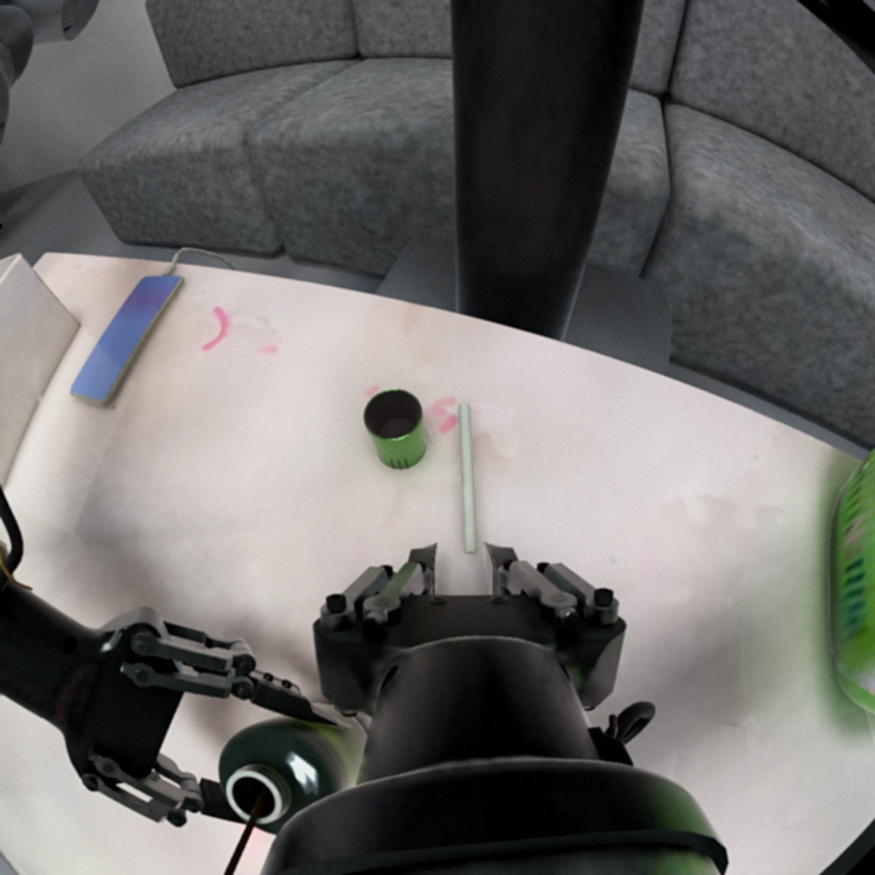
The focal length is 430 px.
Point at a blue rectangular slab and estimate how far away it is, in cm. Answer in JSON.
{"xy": [96, 389], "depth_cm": 32.5}
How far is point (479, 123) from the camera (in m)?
0.236
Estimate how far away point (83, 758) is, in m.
0.098
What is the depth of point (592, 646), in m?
0.101
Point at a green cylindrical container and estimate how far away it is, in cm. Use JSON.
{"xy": [400, 407], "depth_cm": 27.3}
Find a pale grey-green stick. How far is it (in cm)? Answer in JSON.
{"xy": [468, 513], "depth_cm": 26.1}
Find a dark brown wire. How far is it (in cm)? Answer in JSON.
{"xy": [248, 834], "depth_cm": 9.8}
